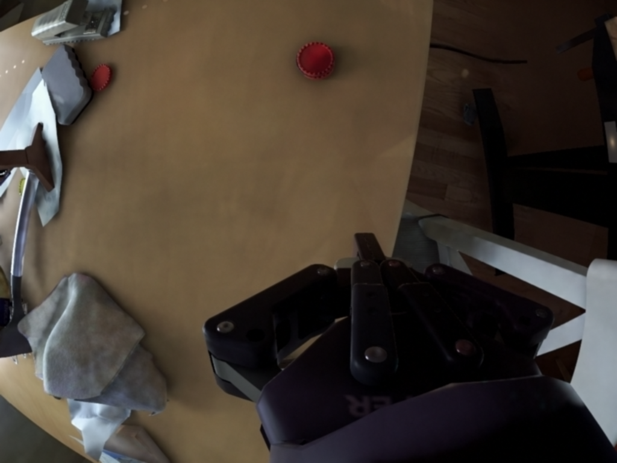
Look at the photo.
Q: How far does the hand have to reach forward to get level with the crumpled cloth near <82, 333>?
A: Around 4.0 centimetres
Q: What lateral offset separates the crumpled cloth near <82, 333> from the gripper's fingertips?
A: Left by 28.1 centimetres
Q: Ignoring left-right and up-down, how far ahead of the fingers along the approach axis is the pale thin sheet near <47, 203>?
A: Around 13.2 centimetres
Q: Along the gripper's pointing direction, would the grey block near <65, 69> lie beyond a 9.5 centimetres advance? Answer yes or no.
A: Yes
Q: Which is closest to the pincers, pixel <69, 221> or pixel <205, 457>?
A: Pixel <69, 221>
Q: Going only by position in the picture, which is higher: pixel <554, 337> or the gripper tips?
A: The gripper tips
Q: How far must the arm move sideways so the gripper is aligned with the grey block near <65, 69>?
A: Left by 32.6 centimetres
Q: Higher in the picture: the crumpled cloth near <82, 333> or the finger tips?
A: The finger tips
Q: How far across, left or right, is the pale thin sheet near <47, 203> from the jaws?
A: Left by 38.0 centimetres
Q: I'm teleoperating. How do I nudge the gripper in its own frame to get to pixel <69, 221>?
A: Left by 33.9 centimetres, down by 2.9 centimetres and forward by 13.0 centimetres
